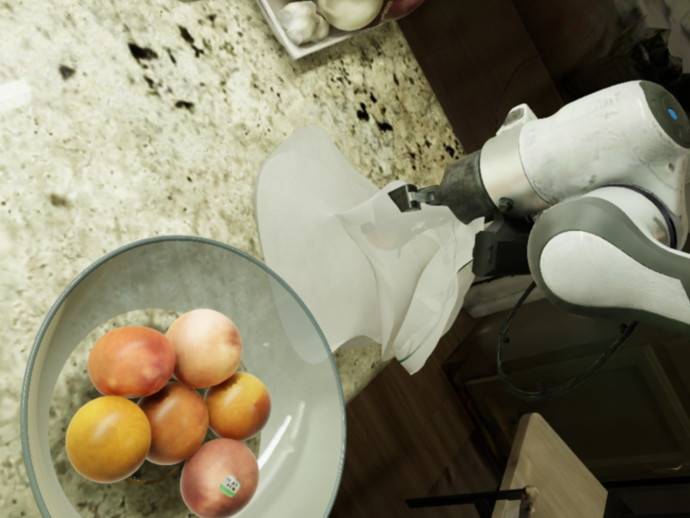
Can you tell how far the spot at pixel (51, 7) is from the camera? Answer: Approximately 0.714 m.
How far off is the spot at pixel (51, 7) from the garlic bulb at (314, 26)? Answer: Approximately 0.305 m.
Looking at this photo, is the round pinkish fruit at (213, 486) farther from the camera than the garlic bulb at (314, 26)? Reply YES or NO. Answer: NO.
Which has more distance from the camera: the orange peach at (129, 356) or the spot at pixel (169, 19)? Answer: The spot at pixel (169, 19).
